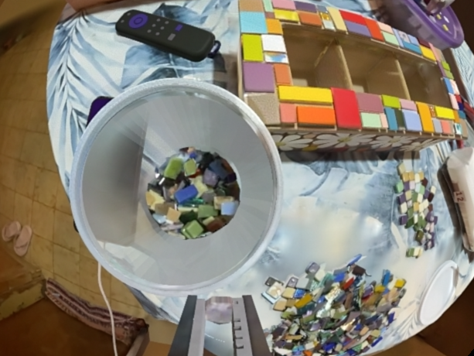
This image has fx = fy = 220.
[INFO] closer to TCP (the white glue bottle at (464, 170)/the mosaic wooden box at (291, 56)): mosaic wooden box
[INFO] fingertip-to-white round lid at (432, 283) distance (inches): 14.9
